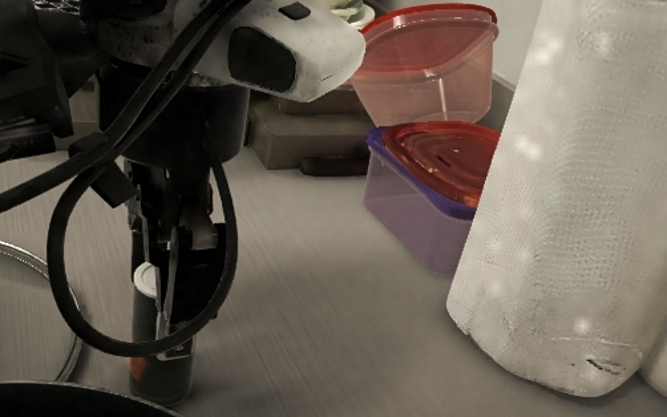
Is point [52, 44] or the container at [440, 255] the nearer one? Point [52, 44] is closer to the camera.
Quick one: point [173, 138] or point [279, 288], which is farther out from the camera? I think point [279, 288].
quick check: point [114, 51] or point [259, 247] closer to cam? Point [114, 51] is nearer.
